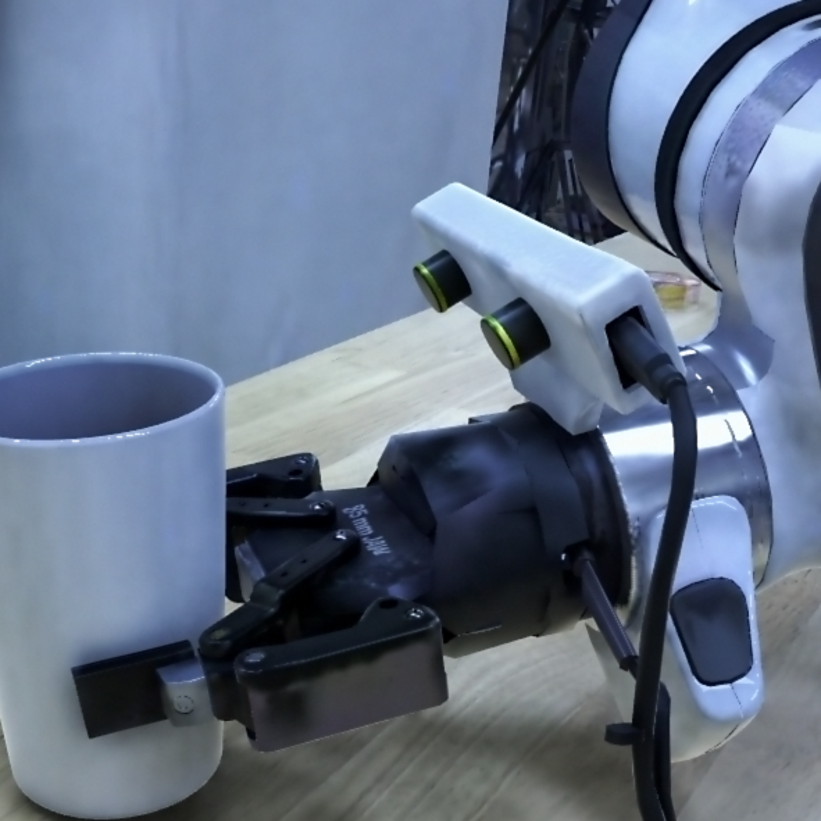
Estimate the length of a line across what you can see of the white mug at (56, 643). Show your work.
Actual size ≈ 14.3 cm
Opposite edges: (56, 357), (56, 812)
Size in the image = 812 - 357 = 455 px
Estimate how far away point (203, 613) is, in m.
0.422
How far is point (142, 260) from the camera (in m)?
1.972
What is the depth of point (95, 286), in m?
2.032
